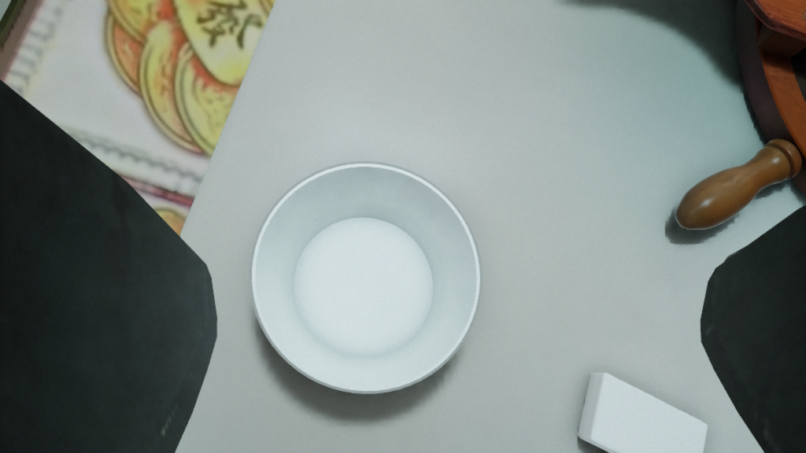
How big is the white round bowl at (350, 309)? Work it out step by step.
Physical size: about 12.3 cm
Opposite edges: (366, 161), (366, 394)
Apparent size = 394 - 161 = 233 px
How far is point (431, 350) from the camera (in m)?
0.393
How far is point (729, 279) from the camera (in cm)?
8.6
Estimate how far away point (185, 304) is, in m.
0.084
